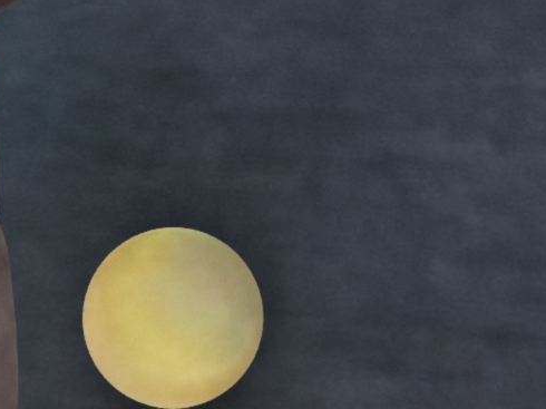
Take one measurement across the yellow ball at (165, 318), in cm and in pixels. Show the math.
Physical size ≈ 6.3 cm
Endpoints: (82, 318), (262, 318)
Apparent size = 262 - 82 = 180 px
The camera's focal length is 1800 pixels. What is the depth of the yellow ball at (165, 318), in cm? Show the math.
Distance = focal length * physical size / apparent size = 1800 * 6.3 / 180 = 63.0 cm
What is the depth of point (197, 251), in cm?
61.9
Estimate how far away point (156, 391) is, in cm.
61.6
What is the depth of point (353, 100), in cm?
80.2
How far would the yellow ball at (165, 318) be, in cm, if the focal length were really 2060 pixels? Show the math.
Distance = focal length * physical size / apparent size = 2060 * 6.3 / 180 = 72.1 cm
